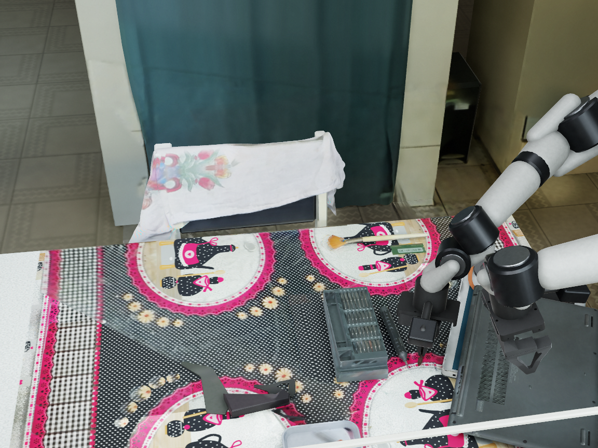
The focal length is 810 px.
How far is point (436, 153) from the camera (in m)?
2.96
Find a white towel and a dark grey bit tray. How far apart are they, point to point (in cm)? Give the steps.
White towel: pixel (177, 201), depth ≈ 175.2 cm
Dark grey bit tray: pixel (356, 323), depth ≈ 143.0 cm
Gap across the image ≈ 44.3 cm
Depth gap = 175.2 − 143.0 = 32.2 cm
Total distance = √(gap across the image² + depth gap²) = √(44.3² + 32.2²) = 54.8 cm
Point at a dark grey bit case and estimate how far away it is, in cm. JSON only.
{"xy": [381, 369], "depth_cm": 137.5}
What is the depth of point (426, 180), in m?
3.03
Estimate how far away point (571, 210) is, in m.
3.06
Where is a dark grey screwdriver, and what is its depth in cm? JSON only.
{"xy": [397, 341], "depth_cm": 143.7}
